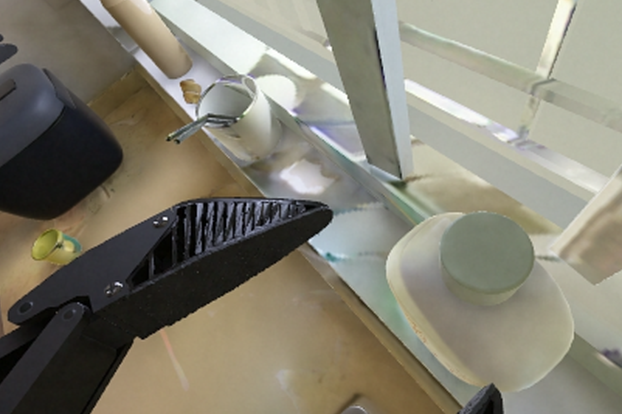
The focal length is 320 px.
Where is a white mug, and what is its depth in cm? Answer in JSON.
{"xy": [253, 127], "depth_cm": 42.7}
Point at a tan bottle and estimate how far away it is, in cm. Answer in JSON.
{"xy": [115, 0], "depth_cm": 51.5}
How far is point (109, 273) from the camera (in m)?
0.096
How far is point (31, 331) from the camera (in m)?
0.090
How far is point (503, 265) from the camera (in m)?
0.125
